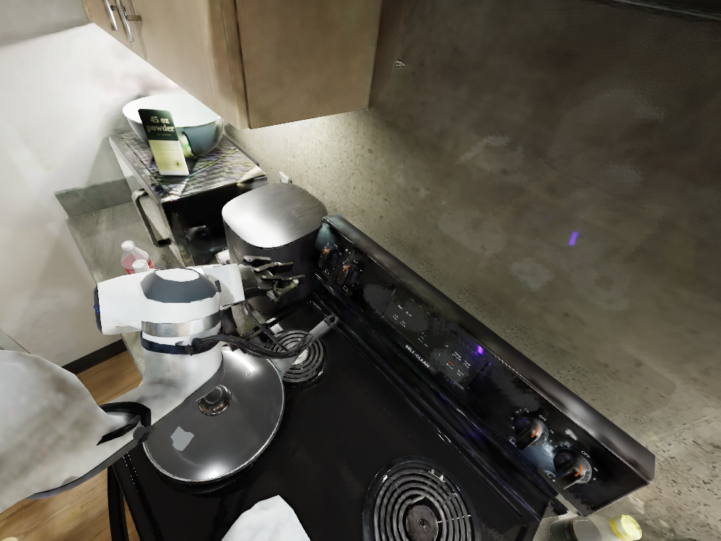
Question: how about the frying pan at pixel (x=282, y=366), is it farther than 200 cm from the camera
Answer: no

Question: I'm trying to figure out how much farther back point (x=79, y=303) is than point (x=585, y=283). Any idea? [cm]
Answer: 87.1

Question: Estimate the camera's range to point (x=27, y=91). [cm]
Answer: 89.5

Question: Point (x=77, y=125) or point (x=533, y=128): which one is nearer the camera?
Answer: point (x=533, y=128)

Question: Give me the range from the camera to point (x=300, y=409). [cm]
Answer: 72.5

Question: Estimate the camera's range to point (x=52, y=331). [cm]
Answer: 136.8

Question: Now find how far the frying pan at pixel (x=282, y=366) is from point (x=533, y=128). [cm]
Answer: 67.2

